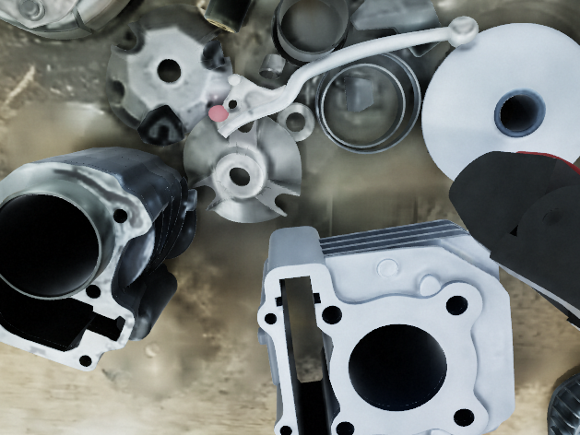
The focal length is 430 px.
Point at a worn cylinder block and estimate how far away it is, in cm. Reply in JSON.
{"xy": [61, 248], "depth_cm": 28.6}
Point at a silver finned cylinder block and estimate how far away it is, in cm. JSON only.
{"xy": [453, 365], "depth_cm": 22.3}
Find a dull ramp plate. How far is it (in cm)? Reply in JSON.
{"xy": [192, 51], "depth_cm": 28.4}
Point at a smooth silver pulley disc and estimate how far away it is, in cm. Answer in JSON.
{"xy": [568, 76], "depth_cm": 26.0}
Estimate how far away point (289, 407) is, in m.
0.233
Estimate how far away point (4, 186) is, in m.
0.242
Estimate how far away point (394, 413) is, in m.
0.230
